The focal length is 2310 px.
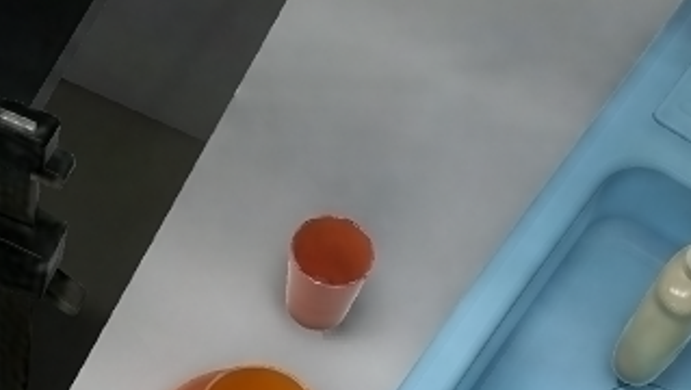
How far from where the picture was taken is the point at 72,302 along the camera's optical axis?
1101mm

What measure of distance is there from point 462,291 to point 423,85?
12.6 cm

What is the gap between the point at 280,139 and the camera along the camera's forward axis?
120.1 cm

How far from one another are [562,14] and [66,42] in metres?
0.322

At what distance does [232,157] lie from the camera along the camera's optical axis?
46.86 inches

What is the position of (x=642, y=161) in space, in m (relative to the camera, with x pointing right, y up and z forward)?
(0.142, 0.016, 1.108)

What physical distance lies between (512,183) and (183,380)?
0.698 feet

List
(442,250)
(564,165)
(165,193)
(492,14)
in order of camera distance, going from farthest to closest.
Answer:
1. (165,193)
2. (492,14)
3. (442,250)
4. (564,165)

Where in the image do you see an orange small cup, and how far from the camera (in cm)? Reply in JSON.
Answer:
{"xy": [319, 287], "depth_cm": 109.8}

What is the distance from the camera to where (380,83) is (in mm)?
1231

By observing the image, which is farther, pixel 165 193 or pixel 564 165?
pixel 165 193

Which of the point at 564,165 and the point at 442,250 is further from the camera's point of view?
the point at 442,250

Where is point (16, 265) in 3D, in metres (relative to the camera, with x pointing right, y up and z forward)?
(-0.153, -0.033, 1.074)

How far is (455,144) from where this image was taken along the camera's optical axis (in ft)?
3.994

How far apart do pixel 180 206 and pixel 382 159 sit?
111 millimetres

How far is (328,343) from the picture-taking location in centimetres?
114.0

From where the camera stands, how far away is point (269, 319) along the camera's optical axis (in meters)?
1.142

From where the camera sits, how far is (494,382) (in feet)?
3.589
